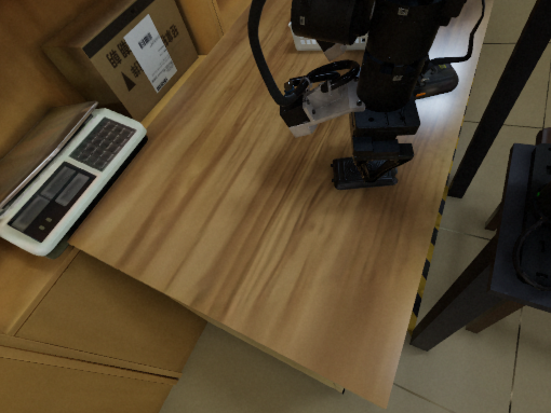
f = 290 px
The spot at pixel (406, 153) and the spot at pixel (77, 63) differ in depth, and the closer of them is the spot at pixel (406, 153).
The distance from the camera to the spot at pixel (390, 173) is 44.3 centimeters.
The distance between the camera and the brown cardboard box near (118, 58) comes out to 66.6 centimeters.
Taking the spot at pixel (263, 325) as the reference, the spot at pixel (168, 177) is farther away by 18.7 centimeters.
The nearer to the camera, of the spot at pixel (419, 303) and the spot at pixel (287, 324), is the spot at pixel (287, 324).
